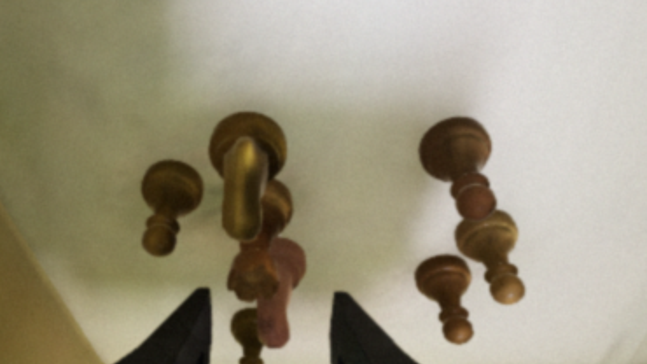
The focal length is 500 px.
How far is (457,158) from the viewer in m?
0.096

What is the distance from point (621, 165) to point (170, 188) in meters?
0.091

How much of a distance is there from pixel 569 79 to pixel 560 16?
1.2 centimetres

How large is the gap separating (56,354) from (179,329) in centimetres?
6.2

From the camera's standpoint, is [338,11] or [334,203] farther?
[334,203]

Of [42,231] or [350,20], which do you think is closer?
[350,20]

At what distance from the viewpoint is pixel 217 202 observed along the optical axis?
0.358 ft

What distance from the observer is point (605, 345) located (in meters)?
0.152

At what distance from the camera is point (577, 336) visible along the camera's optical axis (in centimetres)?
14.9

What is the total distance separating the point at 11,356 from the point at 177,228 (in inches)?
2.10

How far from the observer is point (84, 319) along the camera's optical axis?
0.134m

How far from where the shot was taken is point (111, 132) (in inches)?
3.77

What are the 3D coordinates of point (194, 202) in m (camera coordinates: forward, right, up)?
(0.101, -0.027, -0.004)

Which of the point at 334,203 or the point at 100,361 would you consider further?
the point at 100,361

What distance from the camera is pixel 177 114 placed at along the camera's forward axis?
0.095m

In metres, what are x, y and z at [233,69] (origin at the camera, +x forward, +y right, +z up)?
(0.090, -0.017, 0.020)

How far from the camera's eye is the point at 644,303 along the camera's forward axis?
14.0 cm
